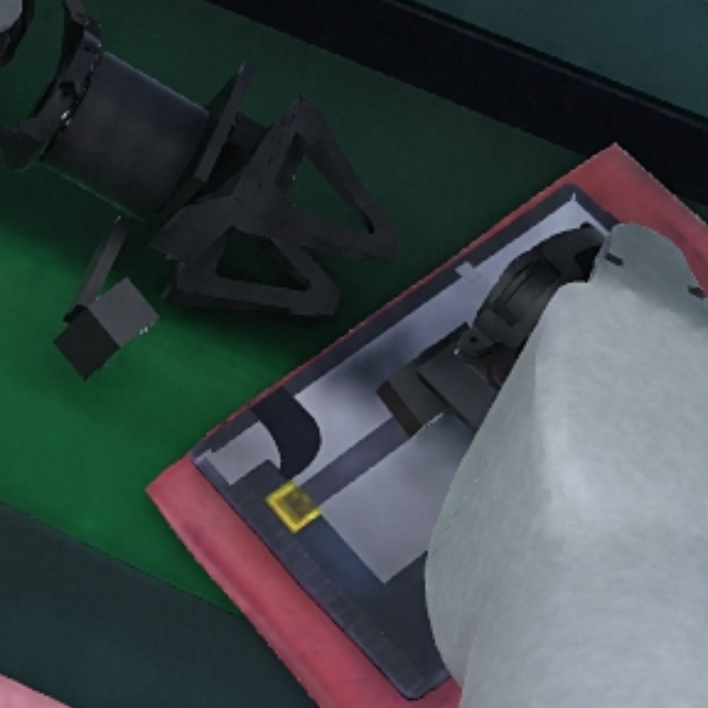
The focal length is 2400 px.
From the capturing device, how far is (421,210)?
114.9 cm

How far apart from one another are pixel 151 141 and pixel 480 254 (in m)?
0.173

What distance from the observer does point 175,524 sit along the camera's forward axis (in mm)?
1043

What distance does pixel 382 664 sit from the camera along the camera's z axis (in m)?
1.009

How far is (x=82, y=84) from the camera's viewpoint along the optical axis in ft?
3.381

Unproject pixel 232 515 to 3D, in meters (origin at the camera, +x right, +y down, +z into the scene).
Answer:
(-0.053, 0.070, 1.048)

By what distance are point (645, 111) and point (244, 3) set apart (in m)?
0.223

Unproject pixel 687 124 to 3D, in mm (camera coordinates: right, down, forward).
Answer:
(164, -113, 1180)

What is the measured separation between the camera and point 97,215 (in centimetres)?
114.9

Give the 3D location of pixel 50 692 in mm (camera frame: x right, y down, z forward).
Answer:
(-127, 141, 1013)

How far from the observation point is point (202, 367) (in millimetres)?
1102

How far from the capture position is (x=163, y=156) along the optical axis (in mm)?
1036

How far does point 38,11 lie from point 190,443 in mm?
271

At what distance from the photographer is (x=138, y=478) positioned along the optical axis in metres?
1.070

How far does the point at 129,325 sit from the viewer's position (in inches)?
39.55
